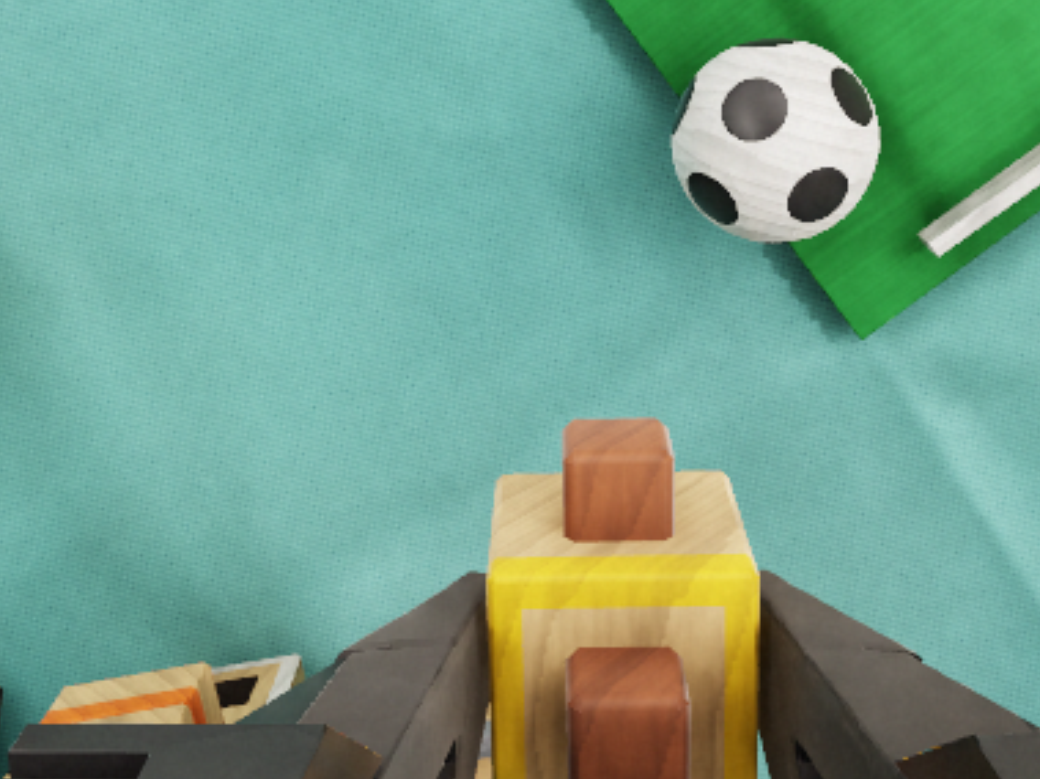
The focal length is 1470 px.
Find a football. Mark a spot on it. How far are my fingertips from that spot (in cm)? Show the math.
Where the fingertips would meet: pixel (617, 629), depth: about 18.8 cm
Football: pixel (808, 154), depth: about 29.3 cm
Ahead = object depth - fingertip depth = 29.3 - 18.8 = 10.5 cm
Right of the fingertips: about 4.3 cm
Down from the fingertips: about -6.4 cm
Straight-line distance = sqrt(ahead^2 + right^2 + down^2) = sqrt(10.5^2 + 4.3^2 + (-6.4)^2) = 13.0 cm
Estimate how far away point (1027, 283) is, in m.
0.349
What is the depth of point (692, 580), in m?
0.168
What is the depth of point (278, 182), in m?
0.347
